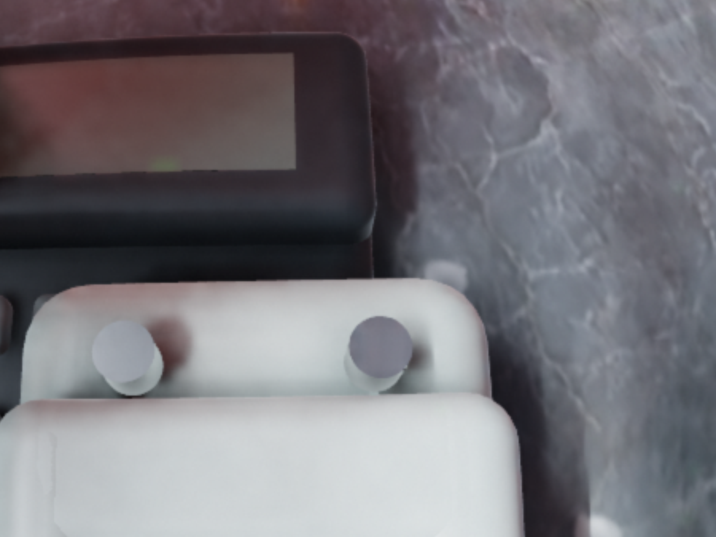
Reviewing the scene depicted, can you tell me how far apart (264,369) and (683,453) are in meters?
0.08

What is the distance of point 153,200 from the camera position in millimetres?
118

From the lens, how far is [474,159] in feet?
0.49

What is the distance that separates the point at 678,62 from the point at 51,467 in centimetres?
14.3

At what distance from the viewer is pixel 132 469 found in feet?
0.26

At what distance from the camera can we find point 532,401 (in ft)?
0.44

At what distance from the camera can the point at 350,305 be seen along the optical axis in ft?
0.33

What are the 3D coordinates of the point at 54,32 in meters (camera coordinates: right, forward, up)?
(-0.059, 0.154, 0.048)

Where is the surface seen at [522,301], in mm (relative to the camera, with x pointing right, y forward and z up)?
(28, 140, -5)

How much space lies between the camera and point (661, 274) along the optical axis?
0.14 meters

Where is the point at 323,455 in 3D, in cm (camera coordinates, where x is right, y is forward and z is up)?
(-0.3, 8.2, -1.9)

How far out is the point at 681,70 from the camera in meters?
0.16

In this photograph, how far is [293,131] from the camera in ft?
0.41

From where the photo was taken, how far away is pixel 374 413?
0.280 ft
